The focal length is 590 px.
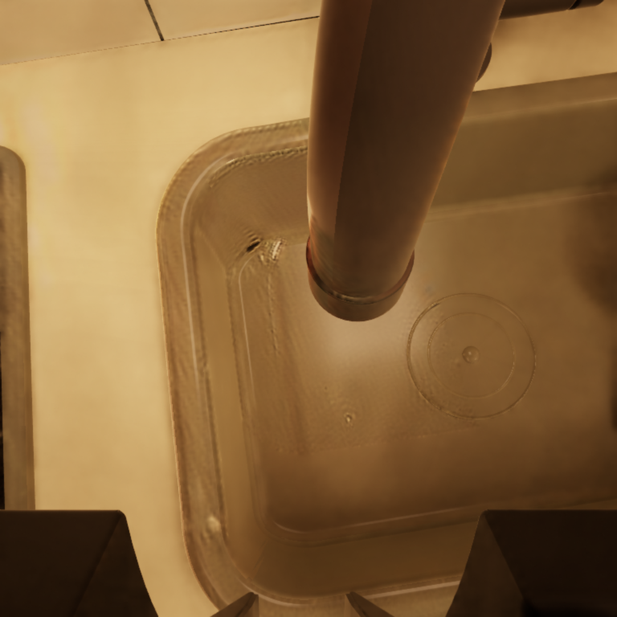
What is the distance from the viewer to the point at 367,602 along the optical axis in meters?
0.129

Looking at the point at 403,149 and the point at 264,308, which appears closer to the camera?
the point at 403,149

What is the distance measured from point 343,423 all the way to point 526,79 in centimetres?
16.1

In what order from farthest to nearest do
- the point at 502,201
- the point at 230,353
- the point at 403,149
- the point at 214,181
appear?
the point at 502,201, the point at 230,353, the point at 214,181, the point at 403,149

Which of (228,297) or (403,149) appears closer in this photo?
(403,149)

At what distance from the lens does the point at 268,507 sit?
0.833 feet

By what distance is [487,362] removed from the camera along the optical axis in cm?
26.7

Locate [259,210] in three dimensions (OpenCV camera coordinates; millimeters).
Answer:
(-22, -43, 261)

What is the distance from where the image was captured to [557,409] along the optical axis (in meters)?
0.260

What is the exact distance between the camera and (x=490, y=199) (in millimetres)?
282

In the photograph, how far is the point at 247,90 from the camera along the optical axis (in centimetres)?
23.7

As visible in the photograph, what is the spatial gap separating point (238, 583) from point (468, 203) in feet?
0.640

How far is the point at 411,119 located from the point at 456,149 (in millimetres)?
183

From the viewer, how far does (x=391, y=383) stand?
26.6cm

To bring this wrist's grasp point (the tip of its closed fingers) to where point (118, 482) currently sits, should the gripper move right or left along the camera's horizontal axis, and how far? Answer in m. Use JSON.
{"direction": "left", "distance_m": 0.063}

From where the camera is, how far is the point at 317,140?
80 mm

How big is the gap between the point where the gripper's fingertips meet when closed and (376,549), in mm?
84

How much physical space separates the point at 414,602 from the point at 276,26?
222mm

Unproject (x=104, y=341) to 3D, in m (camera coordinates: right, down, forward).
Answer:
(-0.074, 0.012, 0.213)

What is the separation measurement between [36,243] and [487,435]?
202mm

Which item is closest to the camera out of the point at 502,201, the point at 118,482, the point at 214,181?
the point at 118,482

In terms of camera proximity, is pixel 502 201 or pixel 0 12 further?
pixel 502 201

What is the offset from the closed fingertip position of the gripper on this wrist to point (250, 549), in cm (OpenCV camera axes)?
(-1.9, 1.1, 6.2)

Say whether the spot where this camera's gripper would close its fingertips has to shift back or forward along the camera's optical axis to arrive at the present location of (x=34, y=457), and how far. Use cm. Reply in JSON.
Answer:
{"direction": "forward", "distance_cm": 5.4}

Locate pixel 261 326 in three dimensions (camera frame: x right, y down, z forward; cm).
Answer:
(-2.2, 0.8, 27.5)

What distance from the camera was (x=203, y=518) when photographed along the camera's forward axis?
191mm

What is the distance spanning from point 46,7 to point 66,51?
24 mm
